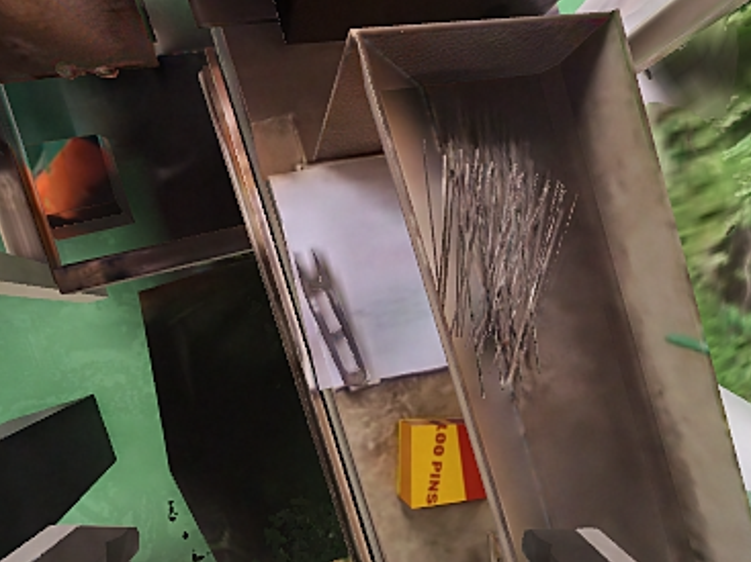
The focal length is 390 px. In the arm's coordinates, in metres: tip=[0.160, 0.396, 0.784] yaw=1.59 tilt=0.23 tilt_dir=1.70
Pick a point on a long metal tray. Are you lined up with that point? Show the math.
Long metal tray: pixel (625, 403)
Going straight down, the gripper lands at: (263, 341)
Error right in the image ≈ 0.221 m
Error up in the image ≈ 0.002 m
Image right, in the arm's axes = (cos(yaw), sin(yaw)) = (cos(1.59), sin(1.59)) = (-0.019, 1.000)
Image up, in the arm's axes = (-sin(yaw), cos(yaw)) = (-1.000, -0.019)
Move = error right × image right + error up × image up = 0.221 × (-0.019, 1.000) + 0.002 × (-1.000, -0.019) = (-0.006, 0.221) m
Goal = tip + move = (0.160, 0.396) + (-0.006, 0.221) = (0.154, 0.617) m
Distance to move = √((-0.006)² + 0.221²) = 0.221 m
Lined up (within 0.02 m)? 0.221 ≥ 0.02, so no
